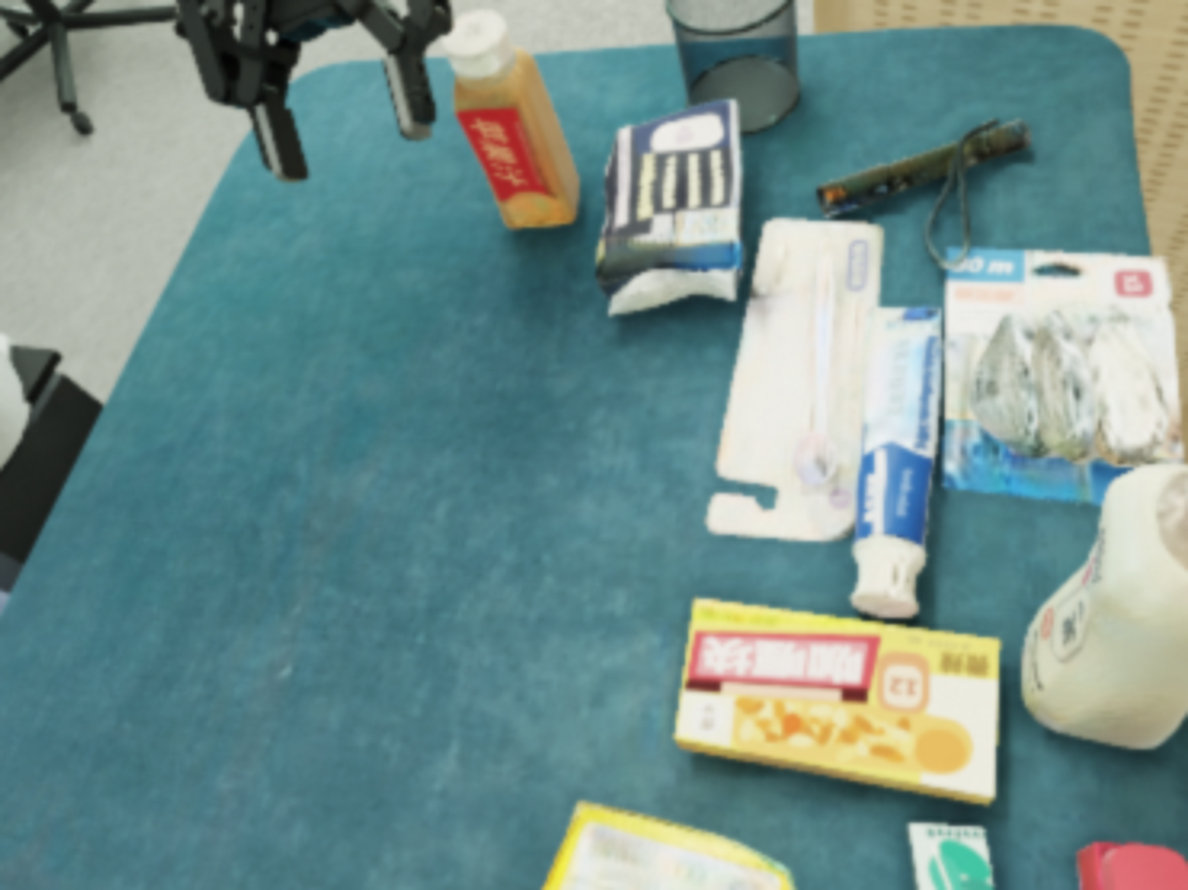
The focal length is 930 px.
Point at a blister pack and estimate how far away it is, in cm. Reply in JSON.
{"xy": [1087, 340], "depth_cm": 54.6}
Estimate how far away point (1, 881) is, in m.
0.529
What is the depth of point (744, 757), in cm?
46.5
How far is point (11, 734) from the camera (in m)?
0.576
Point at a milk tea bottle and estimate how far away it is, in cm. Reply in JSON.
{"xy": [1167, 584], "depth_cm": 30.0}
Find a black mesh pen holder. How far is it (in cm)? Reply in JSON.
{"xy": [754, 40], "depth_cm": 61.8}
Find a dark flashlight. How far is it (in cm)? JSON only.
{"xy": [952, 155], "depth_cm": 61.6}
